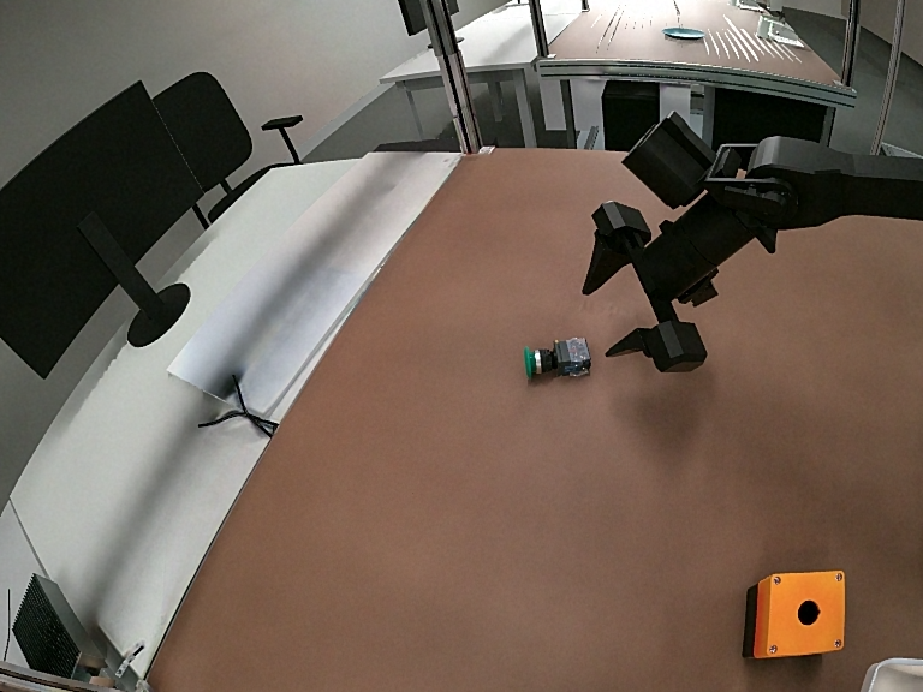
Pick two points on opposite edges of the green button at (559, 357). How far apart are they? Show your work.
Real size ≈ 7.8 cm
Opposite edges: (524, 359), (589, 356)
Apparent size = √((589 − 524)² + (359 − 356)²) = 65 px
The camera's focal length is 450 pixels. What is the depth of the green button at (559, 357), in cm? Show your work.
Depth = focal length × real size / apparent size = 450 × 7.8 / 65 = 54.0 cm
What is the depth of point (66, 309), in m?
0.68
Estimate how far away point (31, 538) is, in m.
0.55
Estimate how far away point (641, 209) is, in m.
0.72
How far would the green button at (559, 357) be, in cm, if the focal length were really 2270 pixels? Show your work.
Depth = focal length × real size / apparent size = 2270 × 7.8 / 65 = 272.4 cm
